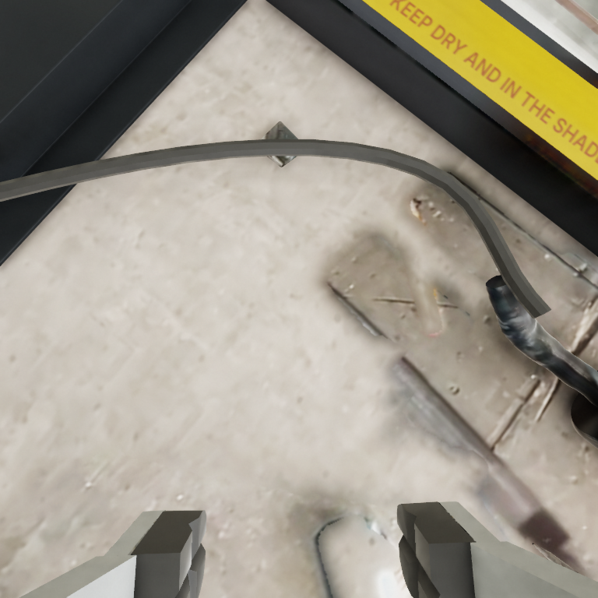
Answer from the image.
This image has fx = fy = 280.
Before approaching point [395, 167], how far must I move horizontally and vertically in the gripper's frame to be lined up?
49 mm right, 134 mm up.
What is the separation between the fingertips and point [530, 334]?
Approx. 140 mm.
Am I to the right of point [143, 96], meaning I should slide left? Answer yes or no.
Yes.
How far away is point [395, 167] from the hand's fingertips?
Approx. 150 mm.
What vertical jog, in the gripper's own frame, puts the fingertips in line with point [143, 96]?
193 mm up.
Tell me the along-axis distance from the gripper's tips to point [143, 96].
Approx. 69 mm.
